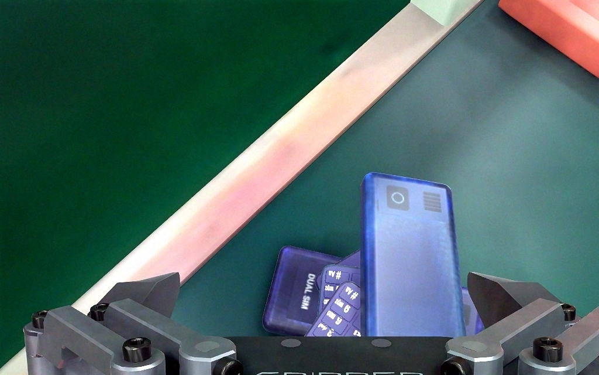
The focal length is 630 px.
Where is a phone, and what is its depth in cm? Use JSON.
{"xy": [420, 242], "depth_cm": 35.1}
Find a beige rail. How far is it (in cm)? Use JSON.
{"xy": [399, 51], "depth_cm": 47.4}
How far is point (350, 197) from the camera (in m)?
0.430
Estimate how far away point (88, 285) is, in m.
0.403
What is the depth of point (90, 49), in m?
0.476
